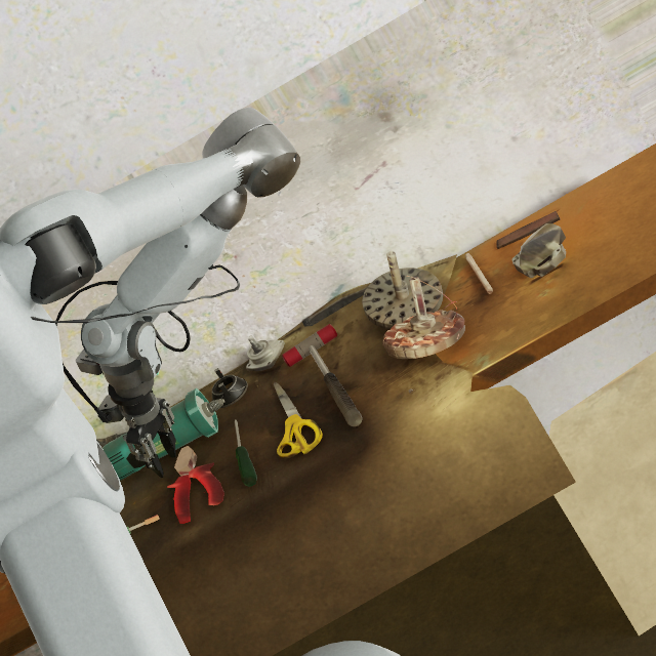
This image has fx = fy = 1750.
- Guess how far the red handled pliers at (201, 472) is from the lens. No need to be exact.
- ~287 centimeters
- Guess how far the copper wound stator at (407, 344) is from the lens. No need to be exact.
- ~276 centimeters
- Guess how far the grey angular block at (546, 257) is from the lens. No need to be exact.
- ~284 centimeters
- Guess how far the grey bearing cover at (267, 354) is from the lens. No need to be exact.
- ~301 centimeters
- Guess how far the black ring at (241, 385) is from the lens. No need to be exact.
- ~301 centimeters
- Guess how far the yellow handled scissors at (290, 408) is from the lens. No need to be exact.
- ~289 centimeters
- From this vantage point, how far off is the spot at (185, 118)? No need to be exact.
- ~285 centimeters
